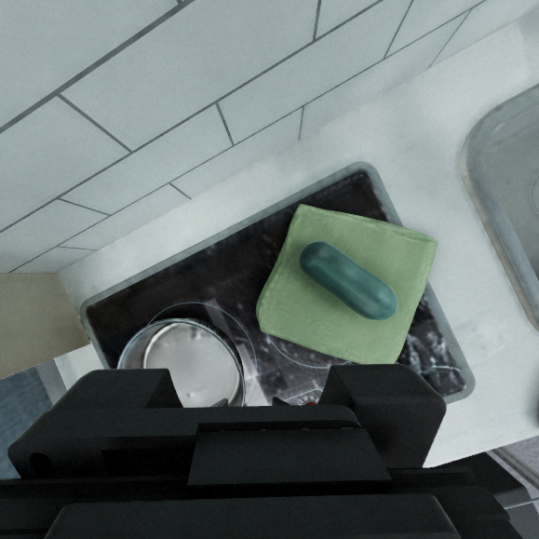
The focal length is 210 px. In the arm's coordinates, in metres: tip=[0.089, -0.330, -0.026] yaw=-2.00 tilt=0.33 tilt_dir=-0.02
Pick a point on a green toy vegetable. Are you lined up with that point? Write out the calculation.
Green toy vegetable: at (357, 285)
Going straight down, the gripper lands at: (254, 380)
Gap right in the image ≈ 0.069 m
Gap up in the image ≈ 0.081 m
Image right, in the arm's axes = (cos(yaw), sin(yaw)) = (cos(-2.00), sin(-2.00)) = (-0.416, -0.909)
Image up, in the arm's axes = (-sin(yaw), cos(yaw)) = (0.909, -0.416)
Move = gap right × image right + gap up × image up = 0.069 × (-0.416, -0.909) + 0.081 × (0.909, -0.416) = (0.045, -0.096) m
Target = tip + move = (0.089, -0.330) + (0.045, -0.096) = (0.134, -0.426) m
Length of the move = √(0.045² + (-0.096)²) = 0.106 m
Lined up (within 0.02 m)? 0.106 ≥ 0.02, so no
